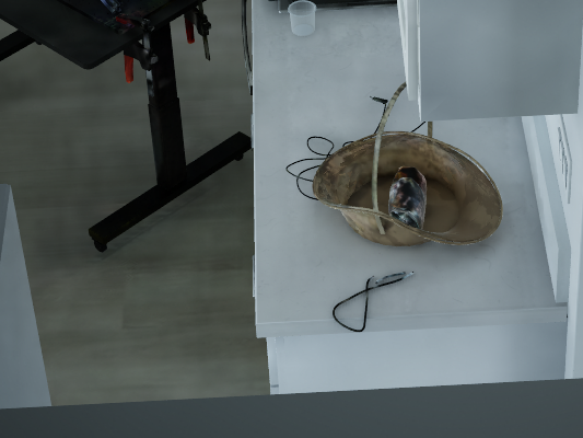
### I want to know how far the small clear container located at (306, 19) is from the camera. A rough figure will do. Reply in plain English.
As far as I can tell, the small clear container located at (306, 19) is 16 feet from the camera.

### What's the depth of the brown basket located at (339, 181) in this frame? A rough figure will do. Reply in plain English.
The scene depth at the brown basket located at (339, 181) is 14 feet.

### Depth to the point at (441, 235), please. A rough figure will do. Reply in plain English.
In this image, the depth of the point at (441, 235) is roughly 14 feet.

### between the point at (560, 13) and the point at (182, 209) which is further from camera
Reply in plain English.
Between the point at (560, 13) and the point at (182, 209), the object deeper in the scene is the point at (182, 209).

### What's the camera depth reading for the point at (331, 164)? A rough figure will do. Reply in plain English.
The camera is separated from the point at (331, 164) by 15 feet.

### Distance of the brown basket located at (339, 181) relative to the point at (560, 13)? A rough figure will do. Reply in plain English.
The direct distance between the point at (560, 13) and the brown basket located at (339, 181) works out to 3 feet.

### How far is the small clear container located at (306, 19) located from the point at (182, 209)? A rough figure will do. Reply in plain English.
Going straight from the small clear container located at (306, 19) to the point at (182, 209) covers 4 feet.

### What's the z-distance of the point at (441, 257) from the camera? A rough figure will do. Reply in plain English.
The camera sees the point at (441, 257) at a depth of 14 feet.

